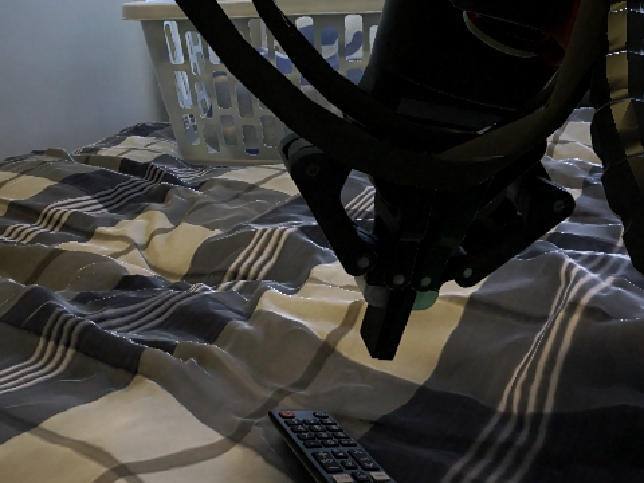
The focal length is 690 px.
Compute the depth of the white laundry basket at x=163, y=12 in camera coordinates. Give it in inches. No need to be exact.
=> 37
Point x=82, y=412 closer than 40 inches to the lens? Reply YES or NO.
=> YES
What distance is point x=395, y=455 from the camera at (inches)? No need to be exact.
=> 16
